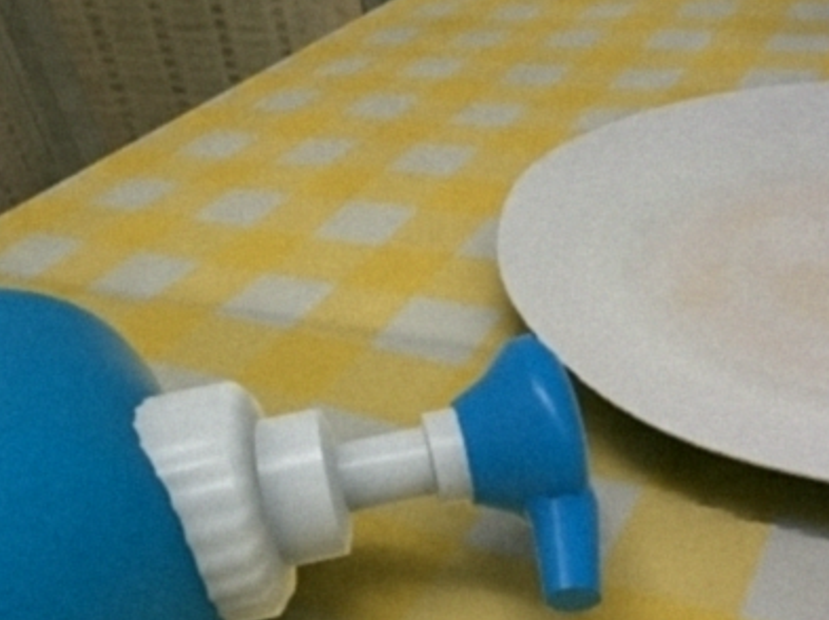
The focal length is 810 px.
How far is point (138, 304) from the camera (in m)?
0.260
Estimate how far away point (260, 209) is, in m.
0.306
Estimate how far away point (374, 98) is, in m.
0.388
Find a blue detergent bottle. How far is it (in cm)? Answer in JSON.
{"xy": [503, 427], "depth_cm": 12.6}
